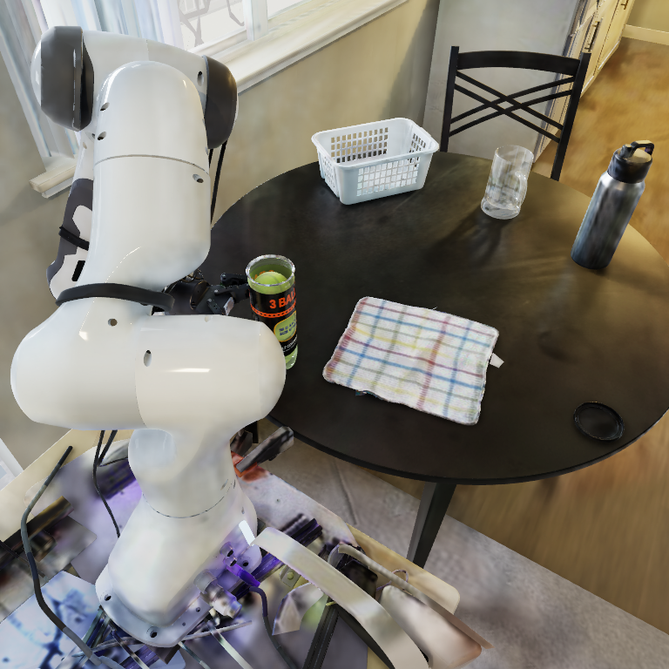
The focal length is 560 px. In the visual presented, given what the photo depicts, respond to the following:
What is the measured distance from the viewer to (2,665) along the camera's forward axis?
27.28 inches

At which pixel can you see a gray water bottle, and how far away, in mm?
(616,196), 1116 mm

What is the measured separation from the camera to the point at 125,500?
2.805 ft

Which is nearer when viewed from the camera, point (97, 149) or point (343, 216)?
point (97, 149)

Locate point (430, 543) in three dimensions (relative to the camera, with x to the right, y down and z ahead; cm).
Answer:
(19.1, 41.5, 111.4)

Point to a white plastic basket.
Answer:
[345,179]

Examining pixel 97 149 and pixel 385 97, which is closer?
pixel 97 149

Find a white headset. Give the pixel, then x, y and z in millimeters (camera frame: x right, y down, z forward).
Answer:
(406, 628), at (89, 365, 695)

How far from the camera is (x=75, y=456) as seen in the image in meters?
0.921

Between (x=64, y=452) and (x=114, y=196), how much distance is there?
58.6cm

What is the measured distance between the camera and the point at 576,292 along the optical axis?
3.916 feet

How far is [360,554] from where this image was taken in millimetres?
743

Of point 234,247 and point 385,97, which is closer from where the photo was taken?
point 234,247

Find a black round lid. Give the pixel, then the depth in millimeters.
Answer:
[598,415], 965 millimeters

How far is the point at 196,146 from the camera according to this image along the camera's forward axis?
1.751 feet

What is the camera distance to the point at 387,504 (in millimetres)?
1662

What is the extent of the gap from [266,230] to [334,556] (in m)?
0.811

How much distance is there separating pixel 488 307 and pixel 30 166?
1.017m

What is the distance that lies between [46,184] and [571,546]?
1637mm

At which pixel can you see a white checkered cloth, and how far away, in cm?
[381, 360], 104.2 cm

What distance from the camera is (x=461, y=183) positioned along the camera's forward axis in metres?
1.494

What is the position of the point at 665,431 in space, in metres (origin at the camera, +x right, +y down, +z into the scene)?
(1.107, 0.324, 1.870)

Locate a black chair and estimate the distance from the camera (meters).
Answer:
(457, 57), 1.836 meters
